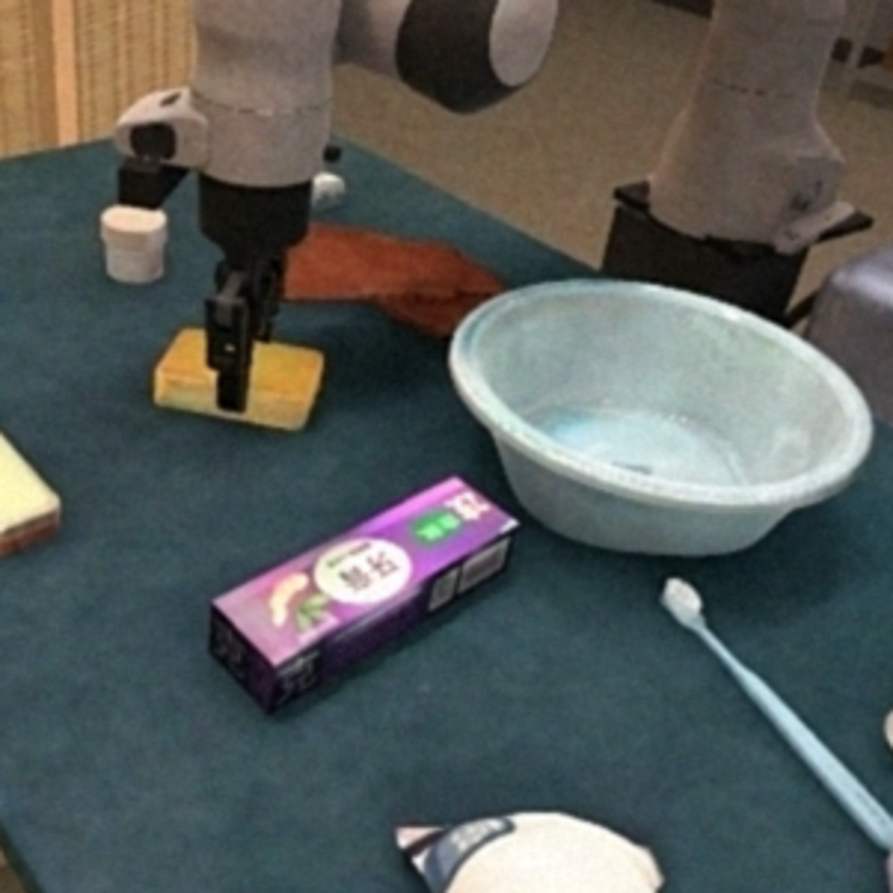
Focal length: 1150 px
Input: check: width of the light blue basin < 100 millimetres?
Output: no
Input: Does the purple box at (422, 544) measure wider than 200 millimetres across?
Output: no
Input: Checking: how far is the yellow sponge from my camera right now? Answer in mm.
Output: 791 millimetres
